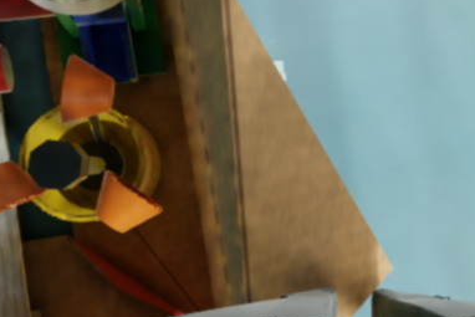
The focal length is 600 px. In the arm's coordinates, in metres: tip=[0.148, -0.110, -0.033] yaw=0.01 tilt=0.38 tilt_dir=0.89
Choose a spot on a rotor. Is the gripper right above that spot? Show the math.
Rotor: at (86, 165)
Spot straight below the gripper: (350, 301)
Gap right in the image ≈ -0.073 m
Gap up in the image ≈ 0.038 m
Image right, in the arm's axes = (cos(yaw), sin(yaw)) = (cos(0.01), sin(0.01)) = (1.000, 0.010)
Image up, in the arm's axes = (-sin(yaw), cos(yaw)) = (-0.010, 1.000)
Move = gap right × image right + gap up × image up = -0.073 × (1.000, 0.010) + 0.038 × (-0.010, 1.000) = (-0.073, 0.037) m
Goal = tip + move = (0.148, -0.110) + (-0.073, 0.037) = (0.075, -0.073) m
Distance to move = √((-0.073)² + 0.037²) = 0.082 m
Lined up (within 0.02 m)? 0.082 ≥ 0.02, so no
